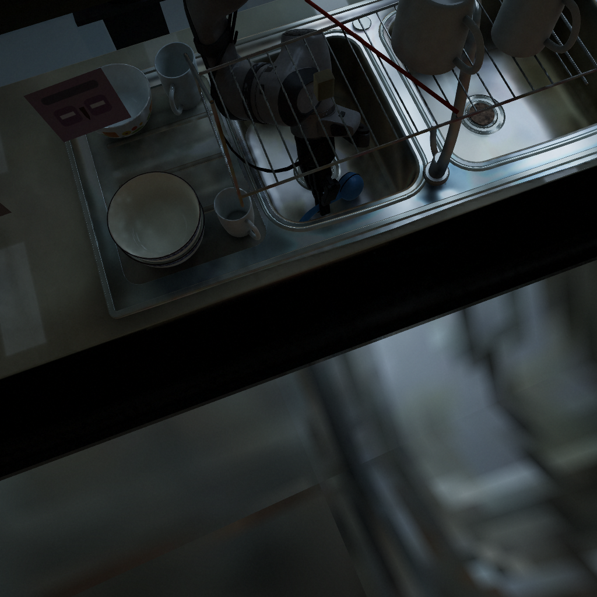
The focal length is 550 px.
Question: checking depth order, the sink tap located at column 434, row 168 or the wire rack located at column 232, row 173 nearer the camera? Answer in a sentence.
Answer: Comparing the sink tap located at column 434, row 168 and the wire rack located at column 232, row 173, the smaller distance from the camera belongs to the wire rack.

Question: checking depth order, the red rod located at column 450, row 106 or the white bowl located at column 155, row 209 nearer the camera? Answer in a sentence.
Answer: Comparing the red rod located at column 450, row 106 and the white bowl located at column 155, row 209, the smaller distance from the camera belongs to the red rod.

Question: checking depth order, the spot at pixel column 543, row 113 or the spot at pixel column 46, row 216 nearer the camera? Answer in a sentence.
Answer: Comparing the spot at pixel column 543, row 113 and the spot at pixel column 46, row 216, the smaller distance from the camera belongs to the spot at pixel column 46, row 216.

Question: checking depth order, the spot at pixel column 195, row 137 or the spot at pixel column 387, row 294 nearer the camera? Answer in a sentence.
Answer: Comparing the spot at pixel column 195, row 137 and the spot at pixel column 387, row 294, the smaller distance from the camera belongs to the spot at pixel column 195, row 137.

Question: checking depth order, the spot at pixel column 418, row 281 or the spot at pixel column 354, row 111 nearer the camera? Answer in a sentence.
Answer: Comparing the spot at pixel column 418, row 281 and the spot at pixel column 354, row 111, the smaller distance from the camera belongs to the spot at pixel column 354, row 111.

Question: Is the camera more than 900 millimetres away from the spot at pixel column 375, row 161? True or false?
Answer: true

Question: what's the real distance the white bowl located at column 155, row 209 to the red rod located at column 450, row 106
Answer in a sentence.
Answer: The straight-line distance between the white bowl located at column 155, row 209 and the red rod located at column 450, row 106 is 528 millimetres.

